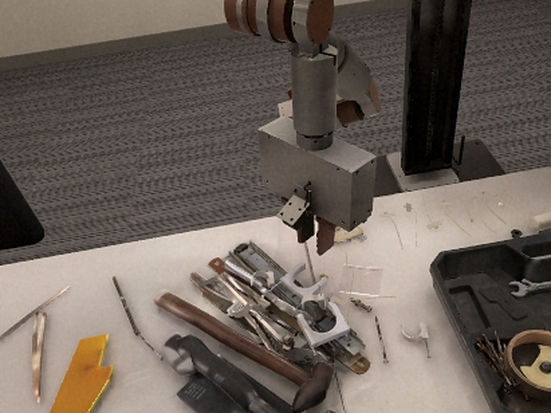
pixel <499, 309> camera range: 66.1 centimetres
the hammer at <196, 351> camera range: 65.5 centimetres
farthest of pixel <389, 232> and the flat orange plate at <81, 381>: pixel <389, 232>
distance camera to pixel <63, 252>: 203.0 centimetres
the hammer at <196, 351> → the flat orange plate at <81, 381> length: 16.7 centimetres
